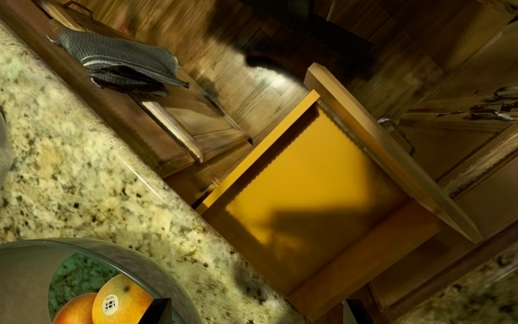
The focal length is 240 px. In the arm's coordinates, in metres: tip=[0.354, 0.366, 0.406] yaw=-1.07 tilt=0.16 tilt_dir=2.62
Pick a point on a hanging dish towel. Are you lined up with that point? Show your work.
Hanging dish towel: pixel (105, 62)
Spot straight below the gripper: (282, 169)
Error right in the picture ≈ -0.291 m
Error up in the picture ≈ 0.183 m
Picture right, in the arm's axes = (cos(yaw), sin(yaw)) = (cos(-1.07), sin(-1.07)) = (0.480, -0.877)
Picture up, in the arm's axes = (-sin(yaw), cos(yaw)) = (0.877, 0.480)
Move = error right · picture right + error up · picture up = -0.291 · (0.480, -0.877) + 0.183 · (0.877, 0.480) = (0.021, 0.343) m
New position = tip + move = (0.354, 0.366) + (0.021, 0.343) = (0.375, 0.709) m
Distance to move = √(0.021² + 0.343²) = 0.344 m
Lined up (within 0.02 m)? 0.344 ≥ 0.02, so no
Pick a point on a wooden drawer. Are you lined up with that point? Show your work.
Wooden drawer: pixel (321, 236)
Spot straight below the gripper: (282, 169)
Error right in the picture ≈ 0.075 m
Error up in the picture ≈ -0.124 m
Picture right, in the arm's axes = (cos(yaw), sin(yaw)) = (cos(-1.07), sin(-1.07)) = (0.480, -0.877)
Picture up, in the arm's axes = (-sin(yaw), cos(yaw)) = (0.877, 0.480)
Move = error right · picture right + error up · picture up = 0.075 · (0.480, -0.877) + (-0.124) · (0.877, 0.480) = (-0.073, -0.125) m
New position = tip + move = (0.354, 0.366) + (-0.073, -0.125) = (0.281, 0.241) m
Distance to move = √((-0.073)² + (-0.125)²) = 0.145 m
Lined up (within 0.02 m)? 0.145 ≥ 0.02, so no
